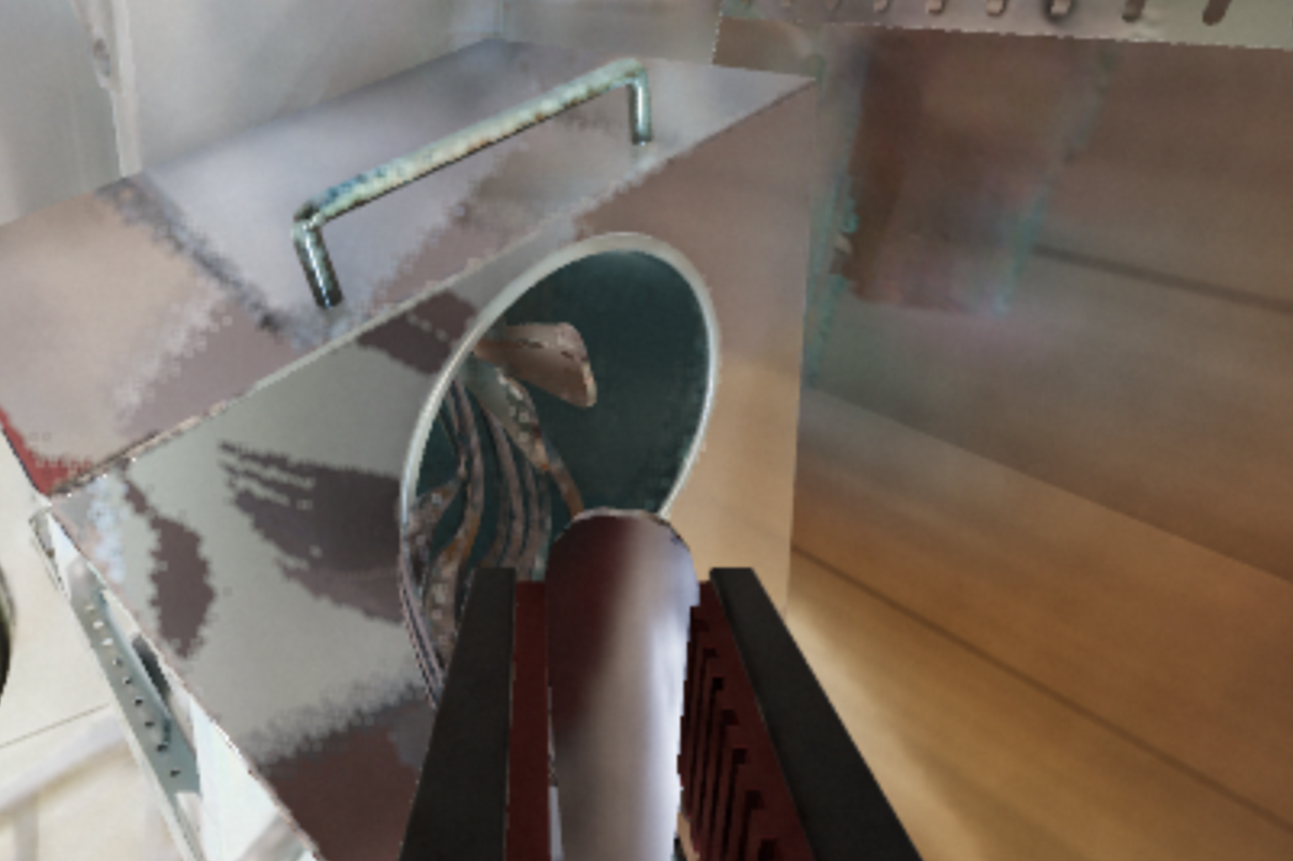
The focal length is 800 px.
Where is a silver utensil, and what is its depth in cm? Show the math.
Location: (630, 620)
Opposite edges: (555, 756), (677, 756)
Size in pixels = 677 - 555 = 122 px
Real size: about 1.3 cm
Depth = focal length * real size / size in pixels = 800 * 1.3 / 122 = 8.5 cm
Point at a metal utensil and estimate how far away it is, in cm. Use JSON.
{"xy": [414, 617], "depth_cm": 15.8}
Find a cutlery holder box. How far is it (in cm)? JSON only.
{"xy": [143, 404], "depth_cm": 15.0}
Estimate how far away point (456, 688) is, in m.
0.07
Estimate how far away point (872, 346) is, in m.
0.42
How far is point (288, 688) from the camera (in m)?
0.19
